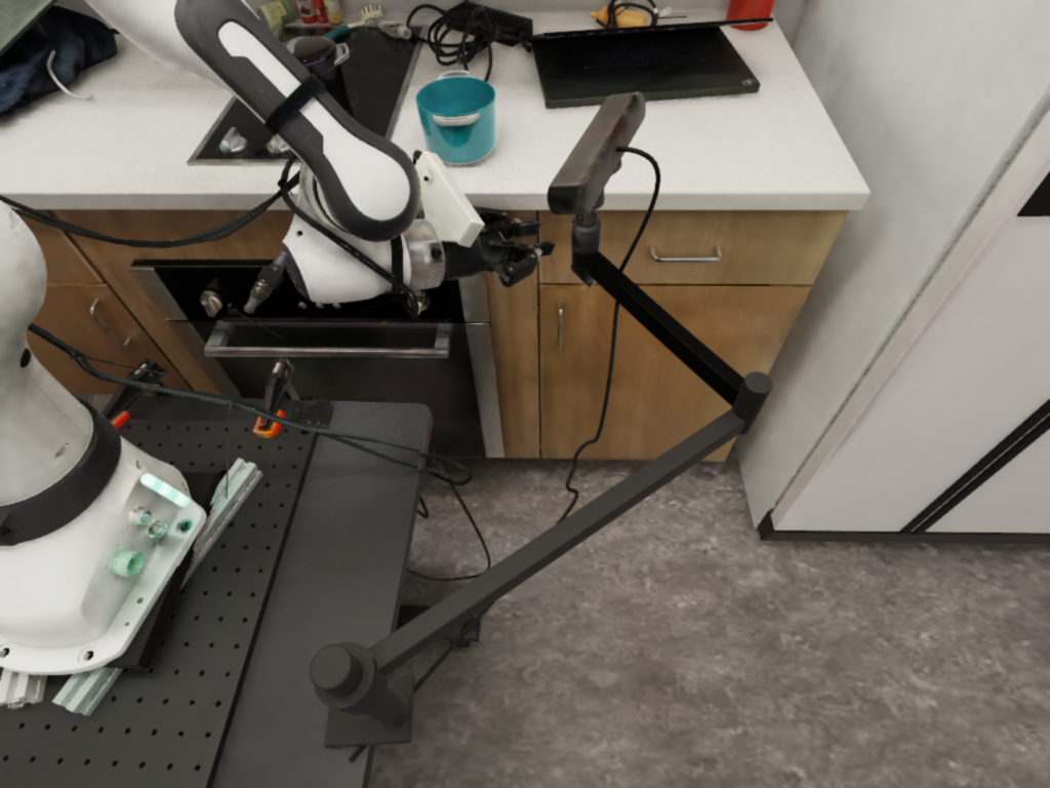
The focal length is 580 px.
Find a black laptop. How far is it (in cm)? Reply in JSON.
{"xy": [662, 64], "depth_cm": 100.0}
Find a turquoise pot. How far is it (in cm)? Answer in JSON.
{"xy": [465, 119], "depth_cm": 77.5}
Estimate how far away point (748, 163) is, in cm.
84.2
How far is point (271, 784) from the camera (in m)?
0.51
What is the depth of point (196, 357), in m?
1.12
